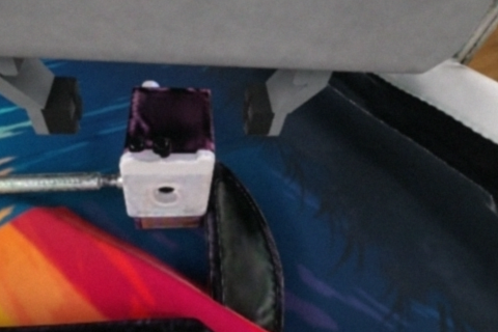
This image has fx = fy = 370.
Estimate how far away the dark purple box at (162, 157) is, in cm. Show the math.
Real size ≈ 4.3 cm
Endpoints: (123, 152), (213, 164)
Size in the image = √((213 - 123)² + (164 - 152)²) = 91 px
Depth = focal length · real size / size in the image = 370 · 4.3 / 91 = 17.5 cm
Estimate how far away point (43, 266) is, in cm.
21.1
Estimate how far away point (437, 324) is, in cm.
22.4
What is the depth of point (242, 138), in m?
0.302
